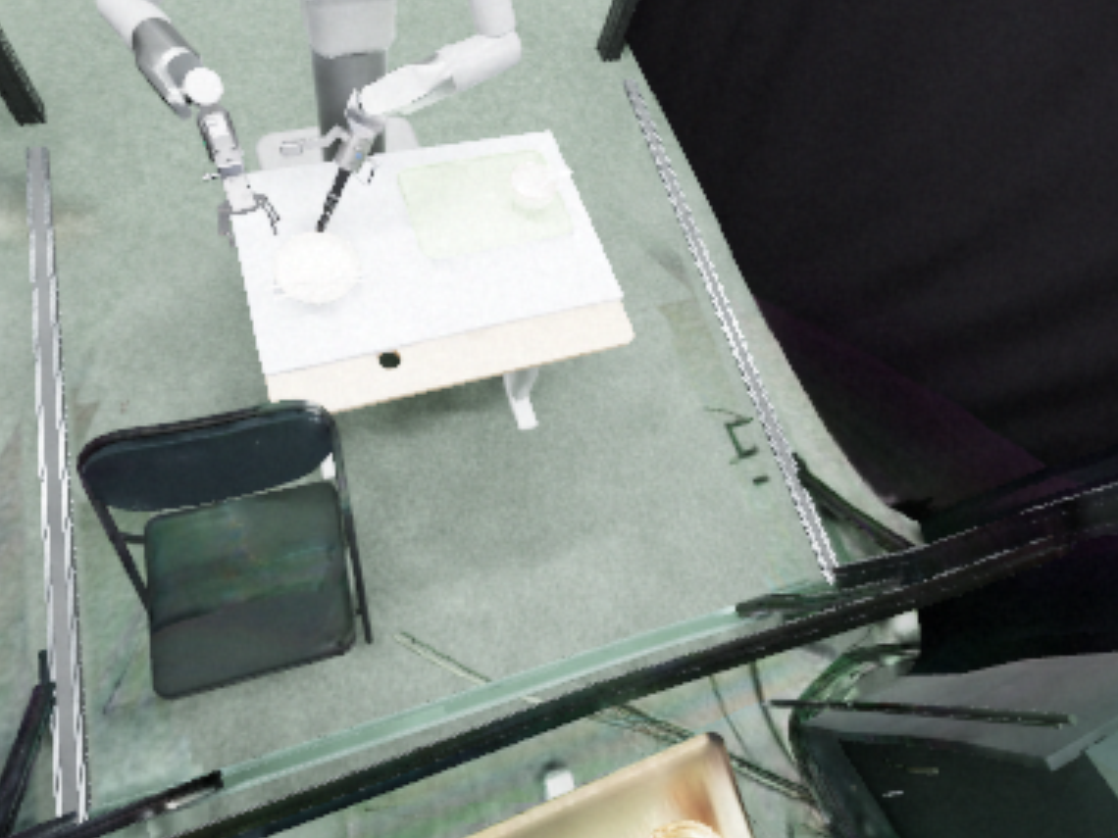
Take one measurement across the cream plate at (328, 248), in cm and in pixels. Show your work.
Actual span ≈ 18.1 cm
Edge pixels: (274, 269), (361, 269)
Span in the image = 361 - 274 = 87 px
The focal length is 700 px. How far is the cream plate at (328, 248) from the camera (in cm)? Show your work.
Depth = focal length × actual span / span in the image = 700 × 18.1 / 87 = 145.6 cm
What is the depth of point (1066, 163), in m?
1.419
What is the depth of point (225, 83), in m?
2.467
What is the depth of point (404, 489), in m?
1.978
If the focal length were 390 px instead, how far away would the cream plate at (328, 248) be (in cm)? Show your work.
Depth = focal length × actual span / span in the image = 390 × 18.1 / 87 = 81.1 cm
